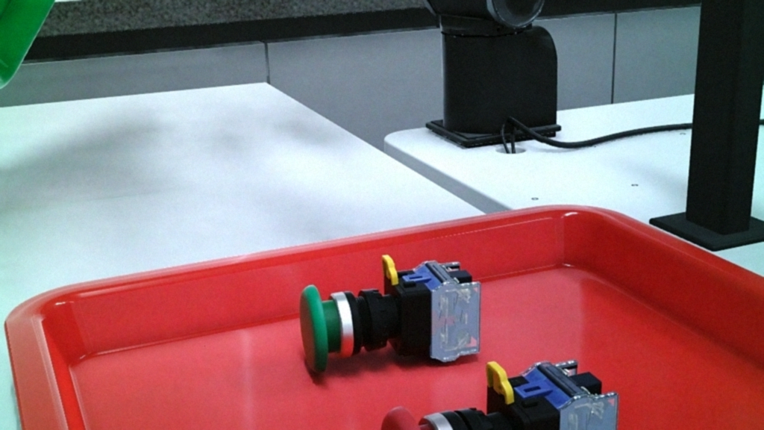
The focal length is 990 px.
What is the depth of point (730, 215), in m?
0.59
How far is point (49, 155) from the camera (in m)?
0.82
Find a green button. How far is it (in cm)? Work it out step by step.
Position in the image: (411, 326)
Endpoints: (299, 319), (480, 302)
Size in pixels = sqrt((480 - 299)^2 + (319 - 302)^2) = 182 px
Real size ≈ 7.8 cm
Depth = focal length * real size / size in pixels = 990 * 7.8 / 182 = 42.4 cm
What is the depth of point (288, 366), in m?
0.43
